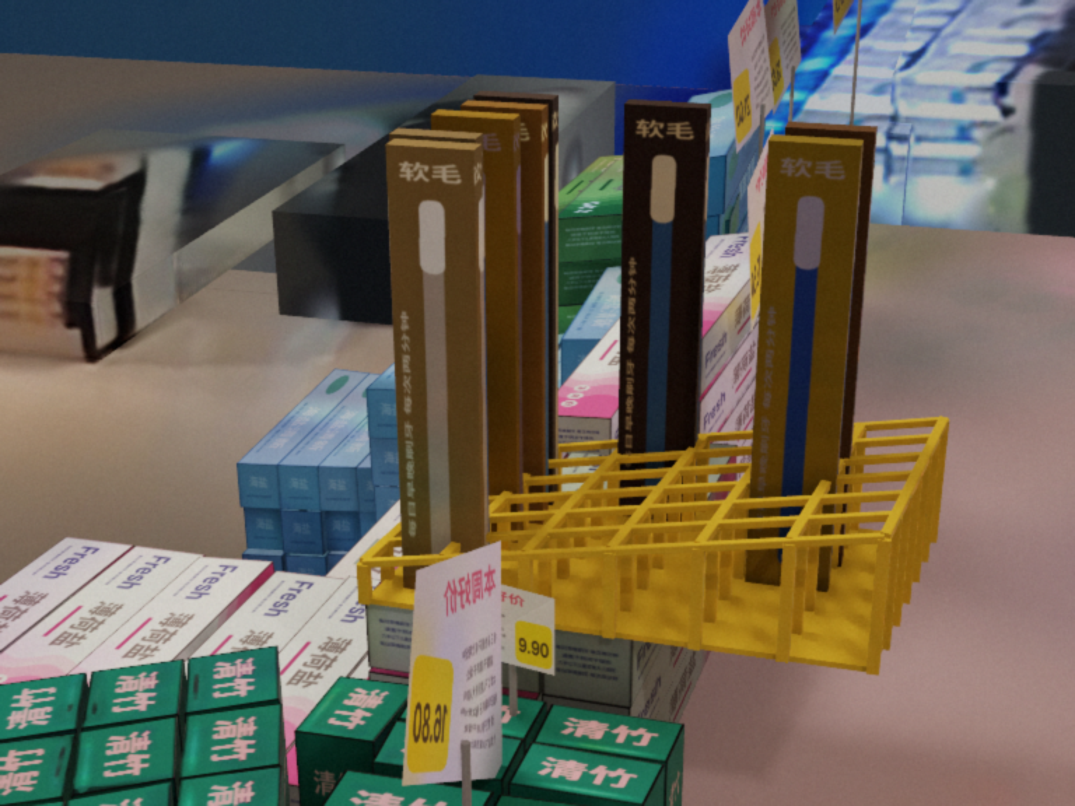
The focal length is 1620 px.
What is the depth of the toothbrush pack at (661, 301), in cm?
87.7
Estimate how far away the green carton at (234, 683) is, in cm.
79.3
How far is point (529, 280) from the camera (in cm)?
83.4
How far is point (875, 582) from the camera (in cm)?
73.3
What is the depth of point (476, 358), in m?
0.76
